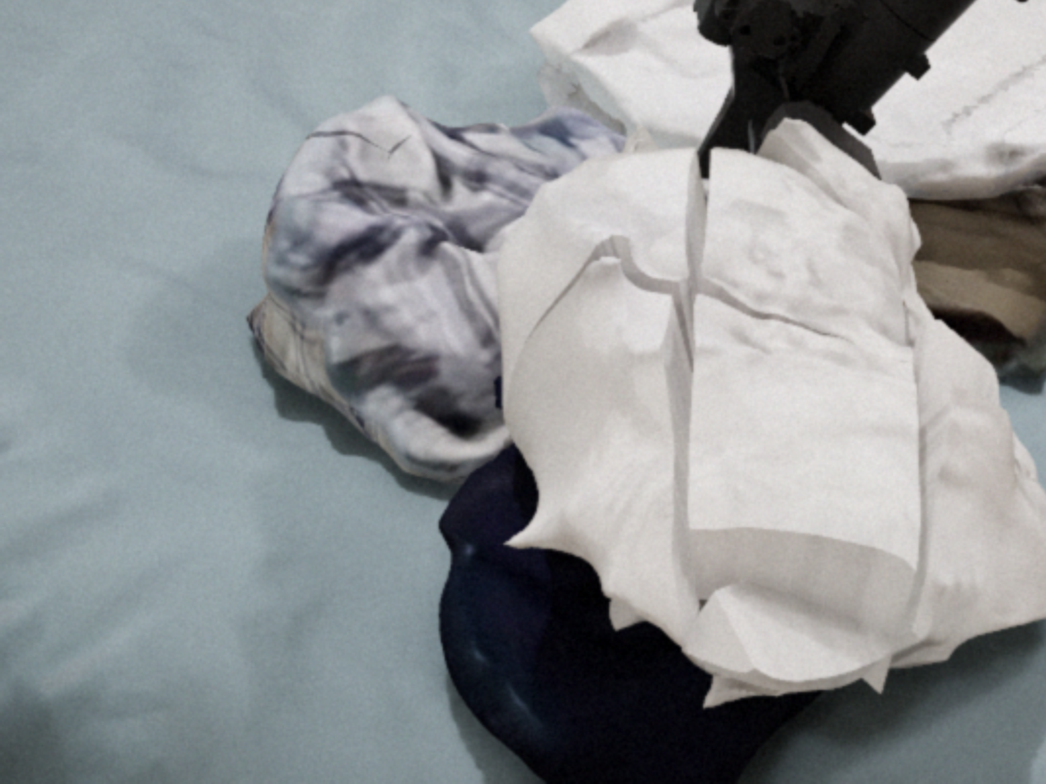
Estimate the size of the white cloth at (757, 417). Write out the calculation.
True span ≈ 21.2 cm
Edge pixels: (503, 544), (945, 325)
Span in the image = √((945 − 503)² + (544 − 325)²) = 493 px
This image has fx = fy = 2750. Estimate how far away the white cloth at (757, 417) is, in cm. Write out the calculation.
Distance = focal length × true span ÷ span in the image = 2750 × 21.2 ÷ 493 = 118.3 cm
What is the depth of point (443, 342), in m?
1.270
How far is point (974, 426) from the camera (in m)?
1.126
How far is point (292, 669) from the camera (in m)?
1.214
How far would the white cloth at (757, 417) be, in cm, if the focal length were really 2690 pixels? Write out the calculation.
Distance = focal length × true span ÷ span in the image = 2690 × 21.2 ÷ 493 = 115.7 cm
